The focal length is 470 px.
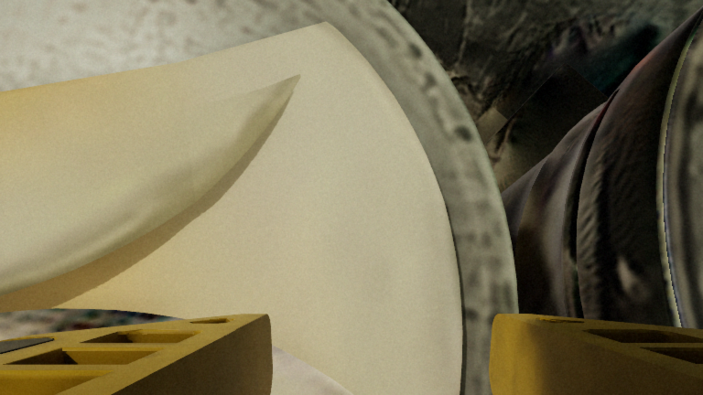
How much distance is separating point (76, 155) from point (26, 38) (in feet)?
0.230

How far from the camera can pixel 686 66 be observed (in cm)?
18.9

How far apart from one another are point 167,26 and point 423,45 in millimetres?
114

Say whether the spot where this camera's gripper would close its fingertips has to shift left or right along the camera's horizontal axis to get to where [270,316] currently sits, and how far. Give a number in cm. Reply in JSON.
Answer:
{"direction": "left", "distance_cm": 3.5}

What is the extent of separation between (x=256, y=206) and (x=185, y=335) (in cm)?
12.2

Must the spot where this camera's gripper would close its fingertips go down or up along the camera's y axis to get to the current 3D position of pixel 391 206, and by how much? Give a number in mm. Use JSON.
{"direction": "up", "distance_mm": 24}

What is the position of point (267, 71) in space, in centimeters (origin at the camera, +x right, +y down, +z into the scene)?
(-3.5, -5.3, 19.7)

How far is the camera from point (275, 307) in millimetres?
171

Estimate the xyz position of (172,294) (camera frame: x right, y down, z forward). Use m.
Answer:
(-0.067, 0.036, 0.175)

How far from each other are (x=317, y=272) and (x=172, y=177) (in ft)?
0.223

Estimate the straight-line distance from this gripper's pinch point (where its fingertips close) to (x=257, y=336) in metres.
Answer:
0.024

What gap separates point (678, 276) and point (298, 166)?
0.474 ft

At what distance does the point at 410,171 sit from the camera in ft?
0.598

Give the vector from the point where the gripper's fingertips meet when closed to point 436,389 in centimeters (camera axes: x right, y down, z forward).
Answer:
(2.3, 3.8, 7.4)

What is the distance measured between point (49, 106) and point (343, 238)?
5.19 inches

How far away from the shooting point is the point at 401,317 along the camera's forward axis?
0.167 meters

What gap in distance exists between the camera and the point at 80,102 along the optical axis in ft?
0.630

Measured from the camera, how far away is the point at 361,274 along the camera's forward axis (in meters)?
0.172

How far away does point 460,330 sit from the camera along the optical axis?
0.540 feet

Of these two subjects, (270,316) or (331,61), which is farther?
(331,61)

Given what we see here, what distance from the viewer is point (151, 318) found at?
0.160 metres

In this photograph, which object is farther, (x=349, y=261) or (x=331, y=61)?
(x=331, y=61)

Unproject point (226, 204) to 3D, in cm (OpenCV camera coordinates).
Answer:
(-4.9, 0.3, 18.4)

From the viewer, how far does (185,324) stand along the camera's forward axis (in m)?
0.068
